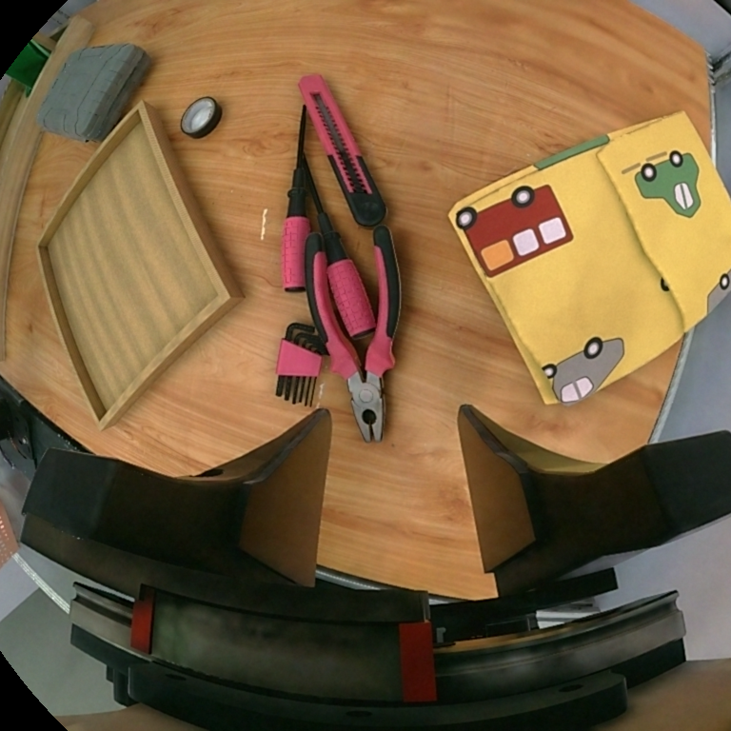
> From the jaws, how far left or right is the grey tool case at (98, 135)?
1) 32.7 centimeters left
2) 32.7 centimeters right
1) 32.7 centimeters left
> Left or right: which way must the jaws travel to line up with the wooden tray wall at (177, 342)?
1) left
2) right
1) left
> Must the jaws be moved left so they line up with the yellow folded cloth at (562, 237)?
1) No
2) Yes
1) No
> The gripper needs to line up with the point at (278, 407); what side-to-side move does that take?
1) 10.0 centimeters left
2) 10.0 centimeters right
1) 10.0 centimeters left
> Forward distance along the approach axis, fingertips to the grey tool case at (98, 135)?
1) 26.3 centimeters
2) 12.2 centimeters
3) 122.3 centimeters
4) 56.8 centimeters
1) 26.3 centimeters
> what sideways move puts the gripper in line with the point at (463, 375)?
1) 4.9 centimeters right
2) 4.9 centimeters left
1) 4.9 centimeters right
> Tool tip moves 13 centimeters along its heading. Still short of the wooden tray wall at (177, 342) afterwards?
1) No
2) Yes
1) No
> From the fingertips, how far forward (along the gripper axis) is the point at (278, 407)?
1) 4.2 centimeters
2) 1.4 centimeters
3) 2.4 centimeters
4) 7.4 centimeters
4) 7.4 centimeters
